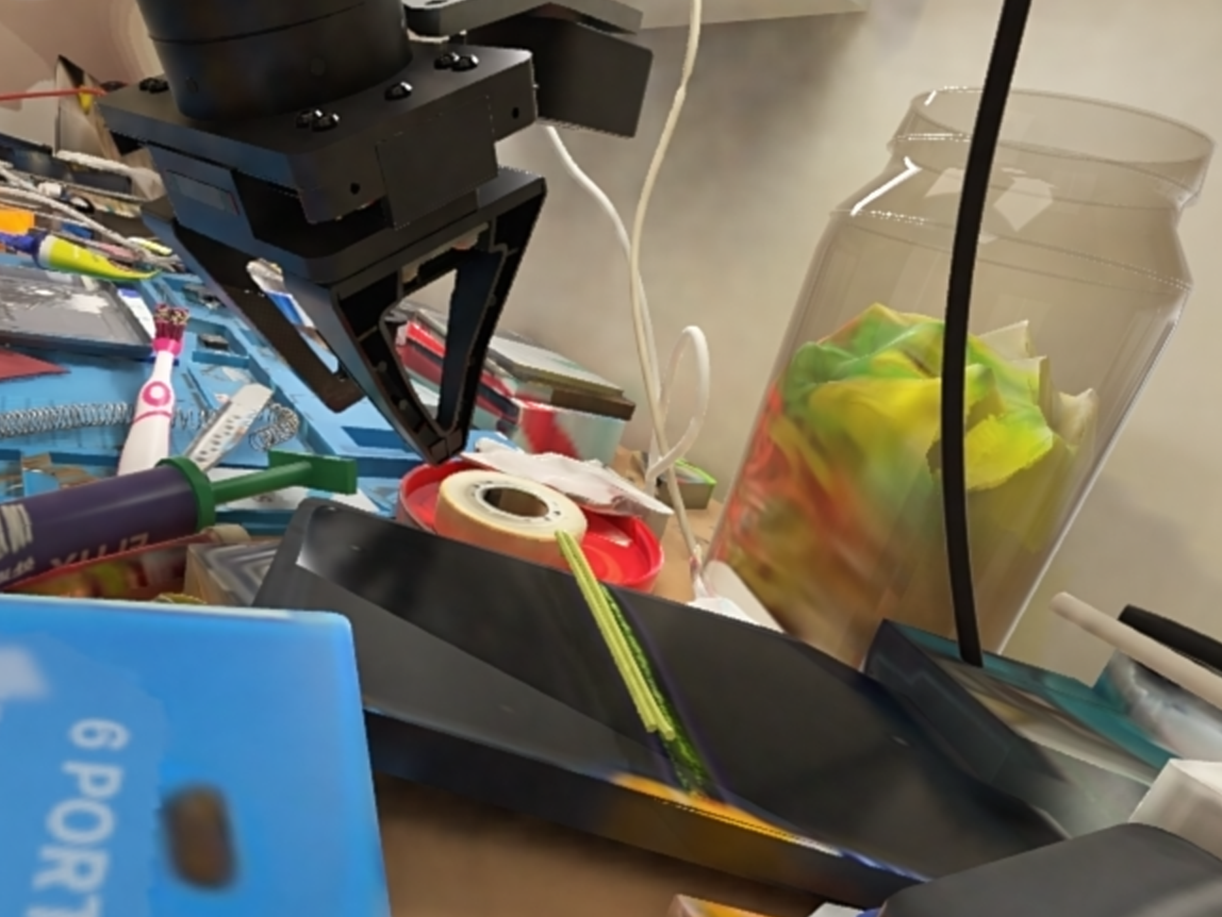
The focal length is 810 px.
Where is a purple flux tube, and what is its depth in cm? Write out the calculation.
Position in the image: (27, 548)
Endpoints: (80, 485), (98, 558)
Span in pixels = √((98 − 80)² + (558 − 485)²) = 75 px
Real span ≈ 1.9 cm
Distance = focal length × real span ÷ span in pixels = 810 × 1.9 ÷ 75 = 20.5 cm
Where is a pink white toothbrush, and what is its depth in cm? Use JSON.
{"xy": [159, 404], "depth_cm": 30.2}
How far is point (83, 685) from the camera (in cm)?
11.3
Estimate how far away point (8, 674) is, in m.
0.112
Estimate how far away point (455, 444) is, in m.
0.247
